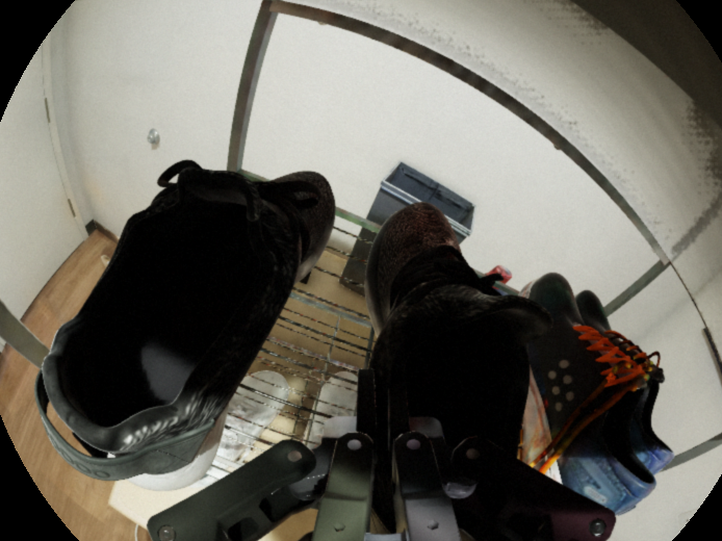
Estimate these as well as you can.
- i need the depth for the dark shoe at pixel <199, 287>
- 17.7 cm.
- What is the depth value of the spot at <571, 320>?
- 24.1 cm.
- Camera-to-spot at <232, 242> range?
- 21.5 cm.
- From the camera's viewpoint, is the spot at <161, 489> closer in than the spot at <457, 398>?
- Yes.
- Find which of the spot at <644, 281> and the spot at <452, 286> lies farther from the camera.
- The spot at <644, 281>.
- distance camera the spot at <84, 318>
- 7.6 cm.
